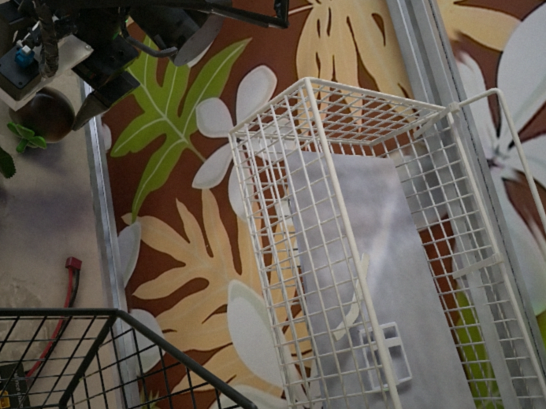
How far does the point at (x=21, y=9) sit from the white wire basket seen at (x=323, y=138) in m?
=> Roughly 0.369 m.
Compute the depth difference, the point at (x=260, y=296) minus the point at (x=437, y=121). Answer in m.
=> by 0.136 m
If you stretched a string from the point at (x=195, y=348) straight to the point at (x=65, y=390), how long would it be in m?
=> The distance is about 0.384 m.
